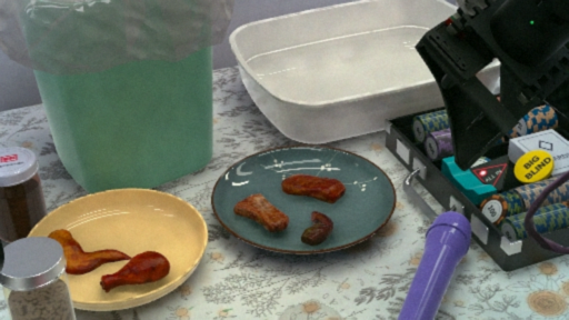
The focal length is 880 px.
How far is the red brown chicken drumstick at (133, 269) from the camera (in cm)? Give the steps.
Real span ≈ 7.3 cm
Edges: (101, 277), (170, 262)
Span in pixels = √((170 - 101)² + (277 - 262)²) = 71 px
Depth = focal length × real span / span in pixels = 880 × 7.3 / 71 = 90.5 cm
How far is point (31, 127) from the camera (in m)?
1.233
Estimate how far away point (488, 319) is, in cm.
89.1
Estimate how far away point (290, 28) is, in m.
1.337
